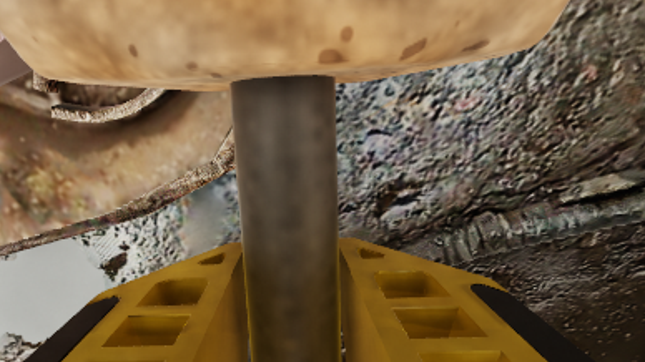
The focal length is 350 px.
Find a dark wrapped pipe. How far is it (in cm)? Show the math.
Pixel: (605, 213)
Edges: (550, 200), (559, 239)
Span in the image = √((559 − 550)² + (239 − 200)²) = 40 px
Actual span ≈ 2.8 cm
Depth = focal length × actual span / span in the image = 350 × 2.8 / 40 = 24.5 cm
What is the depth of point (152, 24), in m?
0.056
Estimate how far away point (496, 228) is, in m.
0.251
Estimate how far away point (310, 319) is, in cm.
7.4
